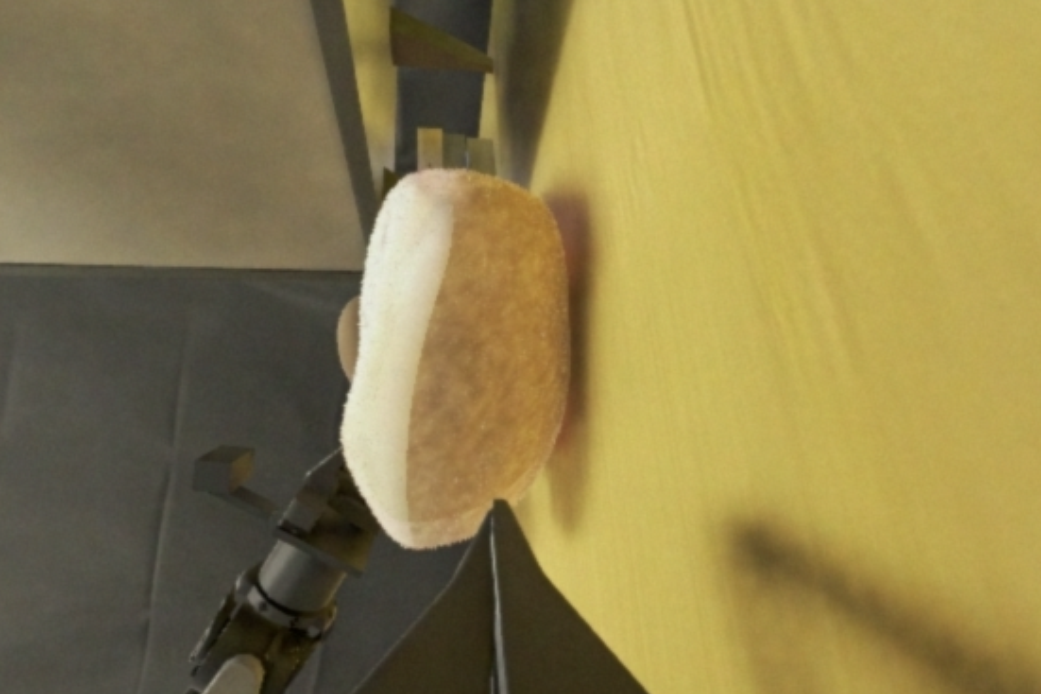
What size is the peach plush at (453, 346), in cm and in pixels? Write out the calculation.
Actual size ~ 17.2 cm
Edges: (450, 168), (458, 540)
Apparent size = sqrt((458 - 450)**2 + (540 - 168)**2) = 372 px
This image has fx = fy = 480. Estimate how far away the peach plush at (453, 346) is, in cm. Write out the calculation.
Distance from the camera = focal length * actual size / apparent size = 480 * 17.2 / 372 = 22.2 cm
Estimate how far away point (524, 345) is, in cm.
21.9
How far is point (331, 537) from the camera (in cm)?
34.4
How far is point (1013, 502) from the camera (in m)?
0.06
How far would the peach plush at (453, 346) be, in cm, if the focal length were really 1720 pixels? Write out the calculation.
Distance from the camera = focal length * actual size / apparent size = 1720 * 17.2 / 372 = 79.5 cm
